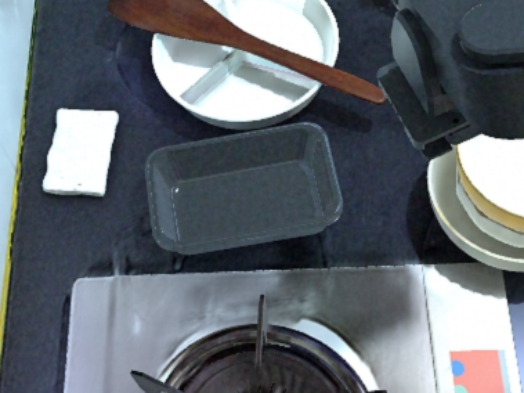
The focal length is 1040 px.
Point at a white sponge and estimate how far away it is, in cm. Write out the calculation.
Position in the image: (72, 152)
Edge pixels: (51, 146), (110, 157)
Span in pixels = sqrt((110 - 51)^2 + (157 - 146)^2) = 60 px
Real span: about 6.5 cm
Depth = focal length * real span / span in pixels = 1040 * 6.5 / 60 = 112.7 cm
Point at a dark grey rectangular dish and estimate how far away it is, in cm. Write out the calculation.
Position in the image: (181, 177)
Edge pixels: (149, 206), (335, 173)
Span in pixels = sqrt((335 - 149)^2 + (206 - 173)^2) = 189 px
Real span: about 17.8 cm
Depth = focal length * real span / span in pixels = 1040 * 17.8 / 189 = 97.9 cm
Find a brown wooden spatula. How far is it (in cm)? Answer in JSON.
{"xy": [181, 14], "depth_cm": 110.8}
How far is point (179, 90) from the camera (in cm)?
110.3
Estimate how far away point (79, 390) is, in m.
0.94
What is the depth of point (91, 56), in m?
1.16
